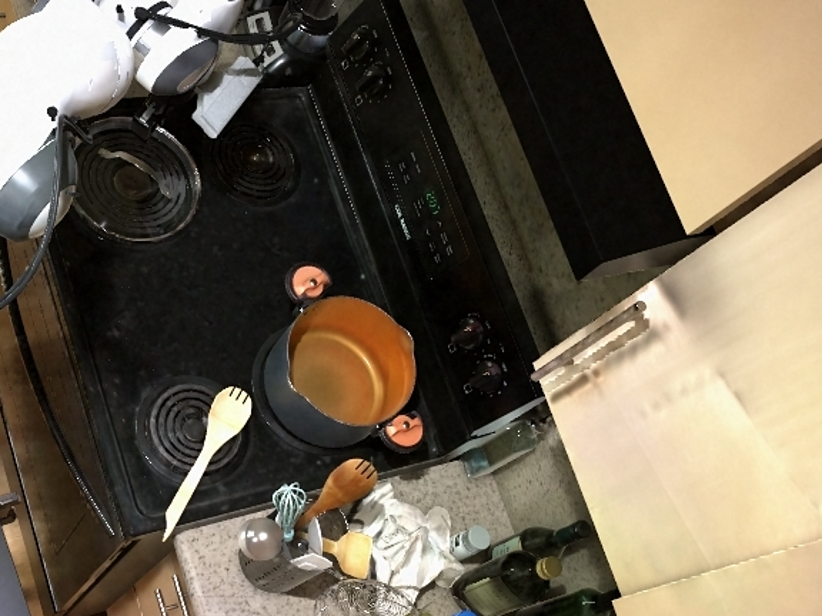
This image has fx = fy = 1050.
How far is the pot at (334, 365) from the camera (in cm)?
173.1
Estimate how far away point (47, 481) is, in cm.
201.6
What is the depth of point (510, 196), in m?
1.73
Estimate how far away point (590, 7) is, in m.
1.07
